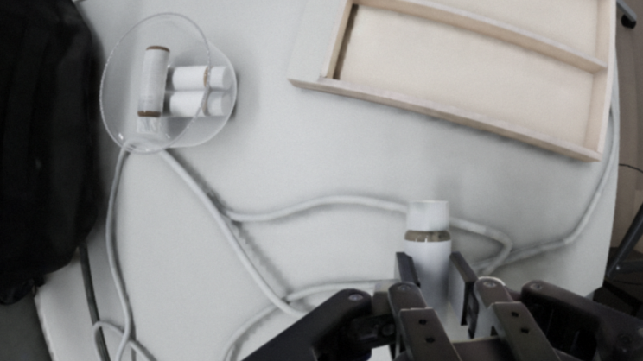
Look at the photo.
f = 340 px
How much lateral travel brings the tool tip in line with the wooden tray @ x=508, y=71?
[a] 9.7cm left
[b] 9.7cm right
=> b
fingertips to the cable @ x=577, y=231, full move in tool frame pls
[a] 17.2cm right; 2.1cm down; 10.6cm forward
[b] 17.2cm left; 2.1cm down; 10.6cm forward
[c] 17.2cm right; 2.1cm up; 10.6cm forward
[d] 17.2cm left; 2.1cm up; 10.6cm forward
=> a
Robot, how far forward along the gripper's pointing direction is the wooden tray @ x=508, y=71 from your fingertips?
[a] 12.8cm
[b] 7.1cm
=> a
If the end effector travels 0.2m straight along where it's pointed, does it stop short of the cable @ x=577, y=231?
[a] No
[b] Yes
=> a
